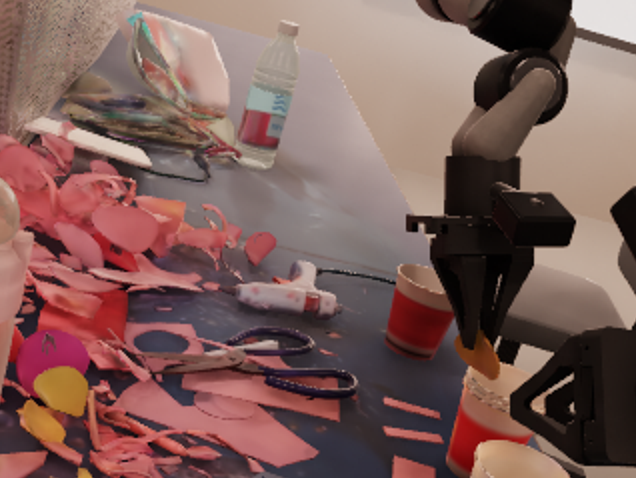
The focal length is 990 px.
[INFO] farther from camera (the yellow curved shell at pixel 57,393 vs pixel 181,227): Pixel 181,227.
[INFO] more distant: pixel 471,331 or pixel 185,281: Pixel 185,281.
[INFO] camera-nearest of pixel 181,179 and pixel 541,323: Pixel 181,179.
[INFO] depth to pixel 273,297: 40.0 inches.
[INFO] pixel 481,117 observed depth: 29.7 inches.
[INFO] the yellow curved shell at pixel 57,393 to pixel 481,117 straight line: 14.7 inches.
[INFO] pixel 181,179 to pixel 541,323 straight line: 38.4 inches.
